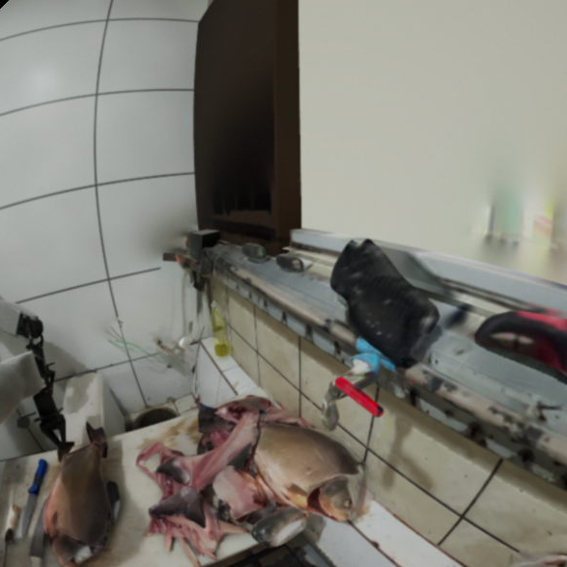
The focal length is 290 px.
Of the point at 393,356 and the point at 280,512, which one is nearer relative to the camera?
the point at 393,356

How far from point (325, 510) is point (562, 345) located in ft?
1.650

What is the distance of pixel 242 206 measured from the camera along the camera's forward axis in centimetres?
75.6

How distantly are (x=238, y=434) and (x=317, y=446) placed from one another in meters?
0.224

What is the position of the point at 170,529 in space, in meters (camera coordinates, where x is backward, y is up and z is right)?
(-0.416, -0.514, -0.253)

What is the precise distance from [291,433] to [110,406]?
878 mm

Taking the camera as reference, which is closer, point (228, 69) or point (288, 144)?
point (288, 144)

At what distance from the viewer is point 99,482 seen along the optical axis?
18.49 inches

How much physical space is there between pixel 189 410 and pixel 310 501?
0.947 m

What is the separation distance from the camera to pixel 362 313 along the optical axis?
34.2cm

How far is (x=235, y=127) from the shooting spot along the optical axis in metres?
0.715

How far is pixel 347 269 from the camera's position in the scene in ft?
1.297

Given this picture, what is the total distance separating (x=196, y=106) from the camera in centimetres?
99.4

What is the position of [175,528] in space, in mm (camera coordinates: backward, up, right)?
(-417, -508, -240)

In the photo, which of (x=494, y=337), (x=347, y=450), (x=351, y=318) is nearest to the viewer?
(x=494, y=337)

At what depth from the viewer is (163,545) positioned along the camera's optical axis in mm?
390

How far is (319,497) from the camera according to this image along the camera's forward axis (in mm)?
451
